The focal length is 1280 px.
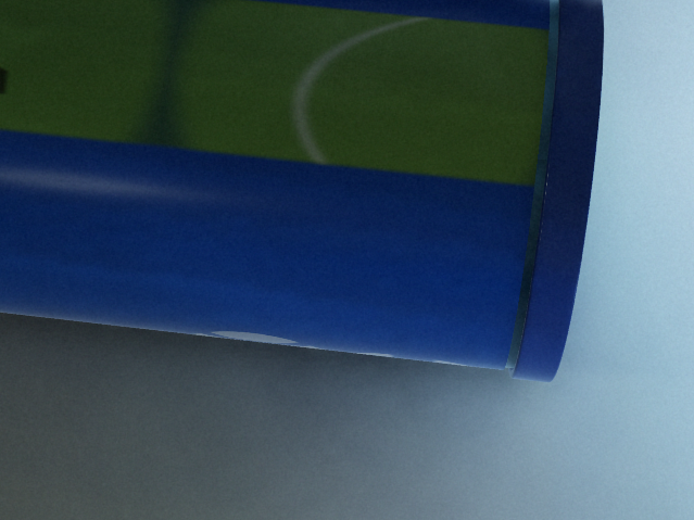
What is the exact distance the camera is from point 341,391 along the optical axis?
261 mm

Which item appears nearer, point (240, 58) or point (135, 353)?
point (240, 58)

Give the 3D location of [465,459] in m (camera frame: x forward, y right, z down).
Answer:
(0.254, 0.024, 0.040)

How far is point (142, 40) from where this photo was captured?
0.213 m

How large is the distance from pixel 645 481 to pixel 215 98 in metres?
0.115

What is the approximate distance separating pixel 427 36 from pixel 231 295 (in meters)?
0.055

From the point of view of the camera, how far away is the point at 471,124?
20.6 centimetres

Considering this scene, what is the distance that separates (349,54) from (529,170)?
1.39 inches

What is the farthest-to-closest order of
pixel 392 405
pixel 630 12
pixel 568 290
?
pixel 630 12
pixel 392 405
pixel 568 290

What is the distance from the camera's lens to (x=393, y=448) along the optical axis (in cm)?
25.5

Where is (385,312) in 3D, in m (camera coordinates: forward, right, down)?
(0.217, 0.006, 0.009)

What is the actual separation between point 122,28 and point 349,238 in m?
0.051

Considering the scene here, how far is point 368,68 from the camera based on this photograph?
0.209 meters

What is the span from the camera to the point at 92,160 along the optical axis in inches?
8.29

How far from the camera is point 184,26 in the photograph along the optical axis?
0.214 m

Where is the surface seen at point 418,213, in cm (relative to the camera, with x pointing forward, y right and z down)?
(20.7, 1.2, -0.8)

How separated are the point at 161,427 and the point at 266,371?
2.4 centimetres

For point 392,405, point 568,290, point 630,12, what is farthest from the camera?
point 630,12

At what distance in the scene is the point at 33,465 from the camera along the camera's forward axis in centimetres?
25.5

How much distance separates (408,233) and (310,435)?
0.214 ft

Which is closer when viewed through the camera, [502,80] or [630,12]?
[502,80]

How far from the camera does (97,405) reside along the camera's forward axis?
26.1 cm

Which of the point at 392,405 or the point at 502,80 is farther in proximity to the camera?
the point at 392,405
